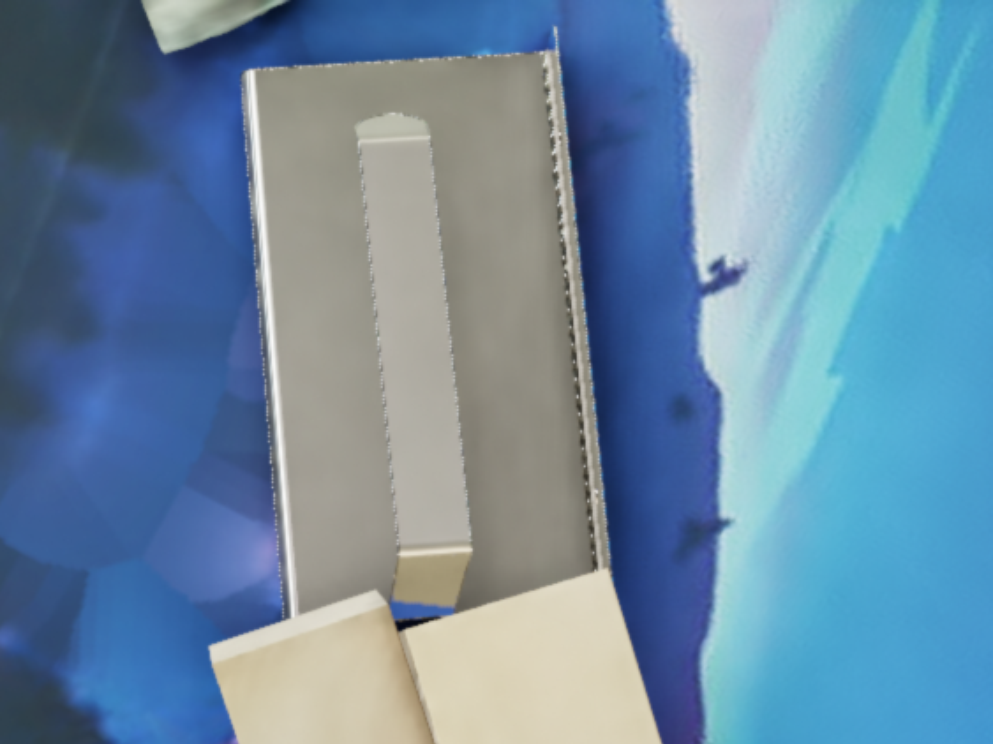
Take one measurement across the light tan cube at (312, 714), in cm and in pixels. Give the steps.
Actual size ≈ 5.1 cm
Endpoints: (238, 739), (414, 680)
Size in the image = √((414 − 238)² + (739 − 680)²) = 186 px
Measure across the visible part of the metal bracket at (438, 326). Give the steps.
Actual size ≈ 9.6 cm
Endpoints: (261, 345), (585, 312)
Size in the image = √((585 − 261)² + (345 − 312)²) = 326 px
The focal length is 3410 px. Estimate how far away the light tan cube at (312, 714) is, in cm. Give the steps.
Depth = focal length × actual size / size in the image = 3410 × 5.1 / 186 = 93.5 cm
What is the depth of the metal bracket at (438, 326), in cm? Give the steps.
Depth = focal length × actual size / size in the image = 3410 × 9.6 / 326 = 100.4 cm
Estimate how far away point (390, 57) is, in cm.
103.3
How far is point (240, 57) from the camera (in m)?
1.033
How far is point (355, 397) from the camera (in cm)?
100.2
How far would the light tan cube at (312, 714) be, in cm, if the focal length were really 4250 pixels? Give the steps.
Depth = focal length × actual size / size in the image = 4250 × 5.1 / 186 = 116.5 cm
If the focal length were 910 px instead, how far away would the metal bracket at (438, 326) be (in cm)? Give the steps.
Depth = focal length × actual size / size in the image = 910 × 9.6 / 326 = 26.8 cm
